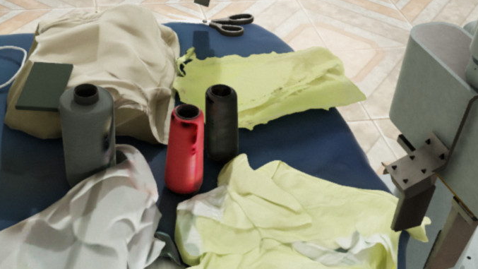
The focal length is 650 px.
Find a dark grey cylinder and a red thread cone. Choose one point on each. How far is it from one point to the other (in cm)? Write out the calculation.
Dark grey cylinder: at (82, 102), depth ~ 85.8 cm
Red thread cone: at (187, 162), depth ~ 91.2 cm
Difference across the image ~ 15.9 cm
Depth difference = 91.2 - 85.8 = 5.4 cm
Total distance = sqrt(difference across the image**2 + depth difference**2) = sqrt(15.9**2 + 5.4**2) = 16.8 cm
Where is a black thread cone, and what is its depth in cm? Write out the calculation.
Pixel: (220, 98)
Opposite edges: (222, 84), (222, 165)
Apparent size = 165 - 84 = 81 px
True size ~ 12.8 cm
Distance = focal length * true size / apparent size = 650 * 12.8 / 81 = 102.7 cm
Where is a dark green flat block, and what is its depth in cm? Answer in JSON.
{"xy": [53, 76], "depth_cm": 99.1}
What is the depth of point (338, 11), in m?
2.989
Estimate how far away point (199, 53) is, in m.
1.257
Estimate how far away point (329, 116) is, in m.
1.126
